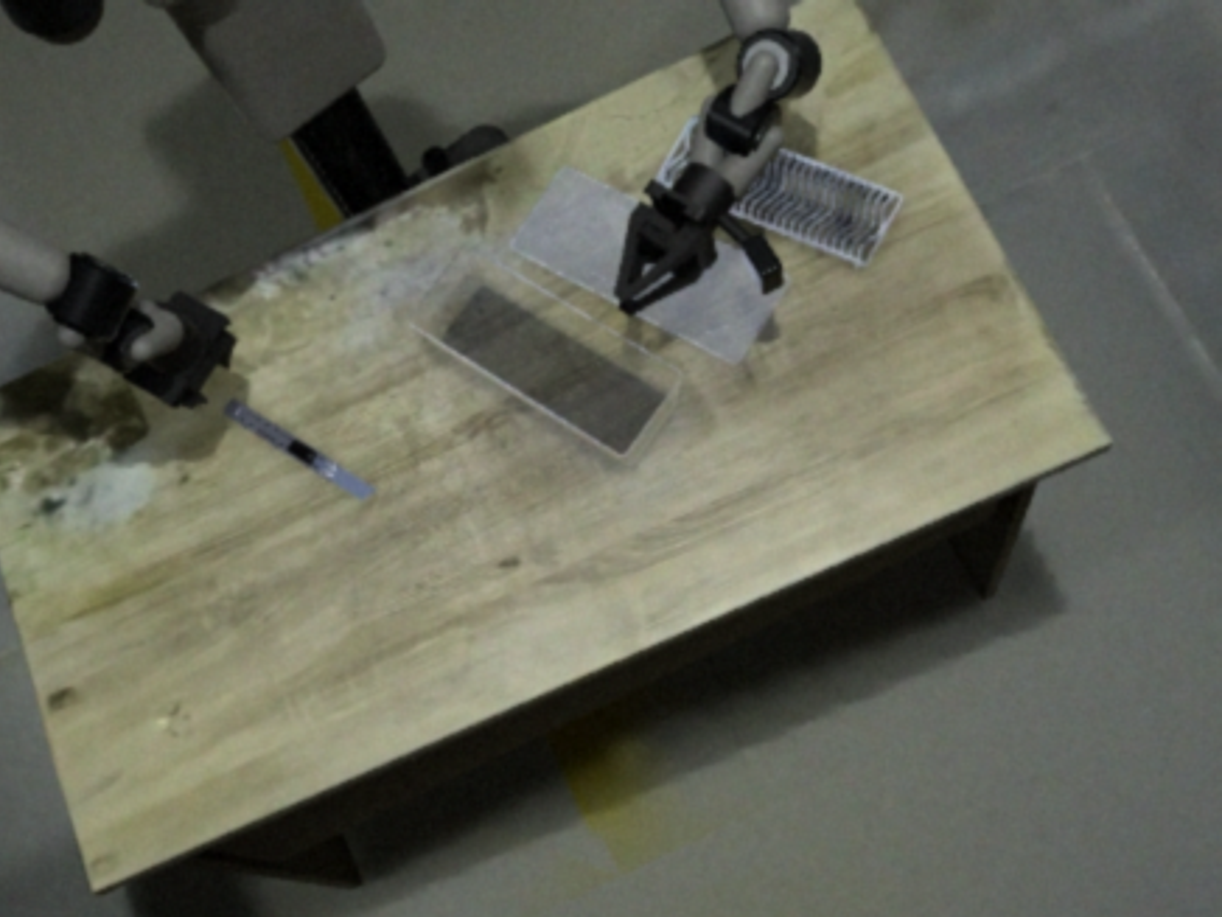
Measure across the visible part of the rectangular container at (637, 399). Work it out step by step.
True size ≈ 11.1 cm
Opposite edges: (519, 398), (575, 309)
Apparent size = √((575 − 519)² + (398 − 309)²) = 105 px
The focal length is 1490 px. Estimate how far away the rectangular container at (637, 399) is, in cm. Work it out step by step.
Distance from the camera = focal length × true size ÷ apparent size = 1490 × 11.1 ÷ 105 = 157.5 cm
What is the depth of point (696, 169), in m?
1.380
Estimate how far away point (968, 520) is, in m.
1.800
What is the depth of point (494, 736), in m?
1.785
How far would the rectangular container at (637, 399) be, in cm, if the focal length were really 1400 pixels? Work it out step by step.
Distance from the camera = focal length × true size ÷ apparent size = 1400 × 11.1 ÷ 105 = 148.0 cm
